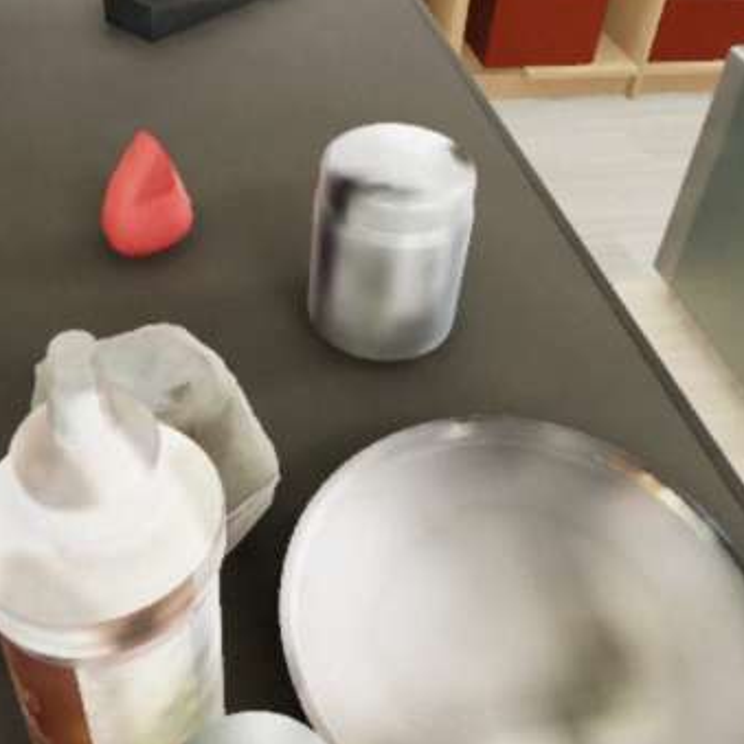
the silver can near <418, 244> major axis length: 9.1 cm
the silver can near <418, 244> measured width: 5.9 cm
measured distance the shallow silver bowl near <486, 622> to the silver can near <418, 244>: 12.8 cm
viewer distance to the silver can near <418, 244>: 33.6 cm
